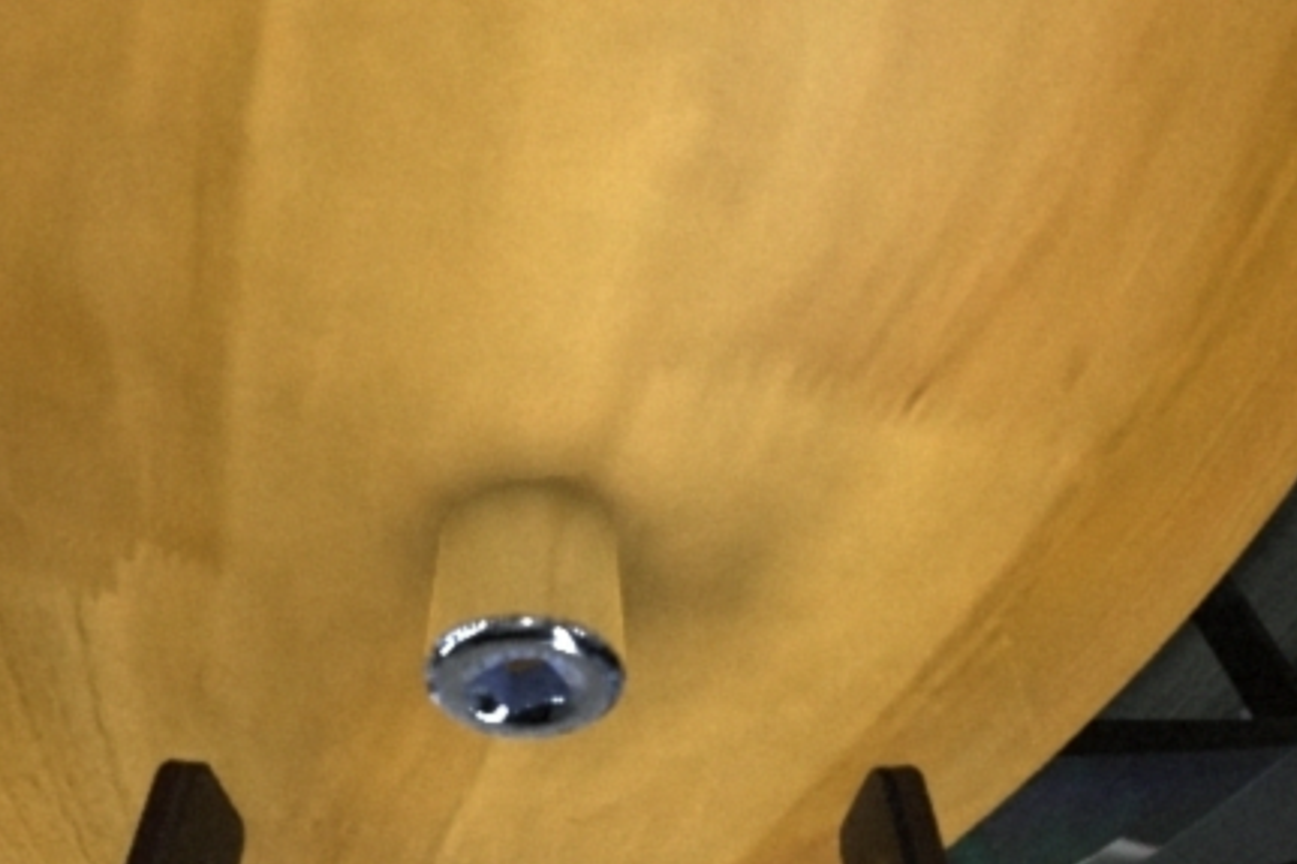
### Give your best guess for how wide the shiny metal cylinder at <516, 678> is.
2.6 centimetres

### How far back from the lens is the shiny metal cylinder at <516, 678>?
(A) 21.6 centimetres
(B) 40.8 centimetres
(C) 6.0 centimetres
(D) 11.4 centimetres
(D)

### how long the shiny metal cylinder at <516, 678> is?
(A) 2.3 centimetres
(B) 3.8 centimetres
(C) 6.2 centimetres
(B)

